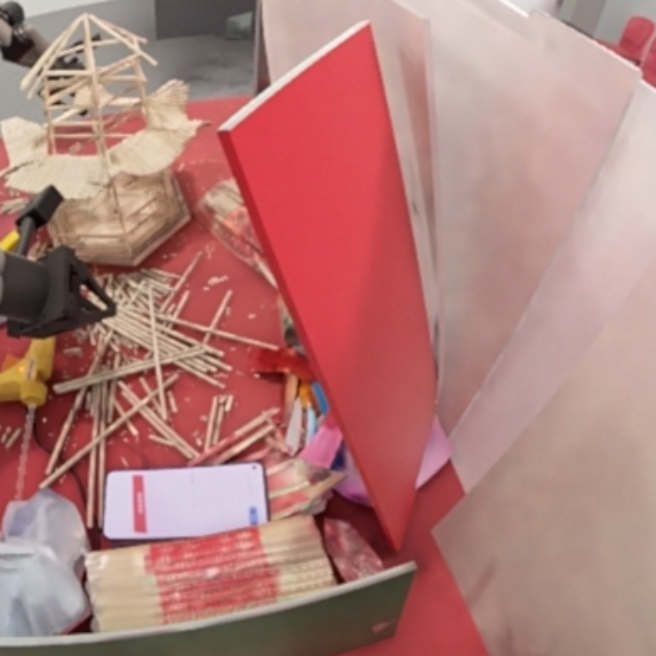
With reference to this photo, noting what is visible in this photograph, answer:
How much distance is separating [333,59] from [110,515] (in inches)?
16.63

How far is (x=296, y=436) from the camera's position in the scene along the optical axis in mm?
446

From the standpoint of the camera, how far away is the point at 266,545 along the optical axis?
36.1cm

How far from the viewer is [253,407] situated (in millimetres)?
500

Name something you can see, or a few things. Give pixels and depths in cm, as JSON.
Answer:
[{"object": "yellow hot glue gun", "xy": [15, 375], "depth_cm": 45.8}, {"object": "red board", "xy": [283, 142], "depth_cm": 16.3}, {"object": "wooden stick pagoda model", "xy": [100, 204], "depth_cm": 65.6}, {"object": "translucent plastic bag", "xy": [34, 601], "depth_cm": 29.9}]

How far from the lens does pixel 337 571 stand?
0.405 metres

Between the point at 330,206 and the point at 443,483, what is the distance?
36.3 centimetres

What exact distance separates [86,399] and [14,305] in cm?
17.4

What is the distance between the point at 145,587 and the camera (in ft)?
1.061

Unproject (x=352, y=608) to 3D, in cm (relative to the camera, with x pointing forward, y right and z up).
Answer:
(28.2, 1.5, -19.3)

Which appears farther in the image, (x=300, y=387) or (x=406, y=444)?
(x=300, y=387)

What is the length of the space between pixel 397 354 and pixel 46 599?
0.363m

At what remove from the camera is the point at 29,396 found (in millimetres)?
445

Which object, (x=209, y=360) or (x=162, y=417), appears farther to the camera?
(x=209, y=360)

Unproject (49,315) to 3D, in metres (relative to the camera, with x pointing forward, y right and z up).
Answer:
(0.359, -0.243, 0.009)

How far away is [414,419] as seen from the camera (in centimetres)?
39.2

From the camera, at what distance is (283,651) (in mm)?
305

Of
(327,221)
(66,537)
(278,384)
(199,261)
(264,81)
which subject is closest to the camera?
(327,221)
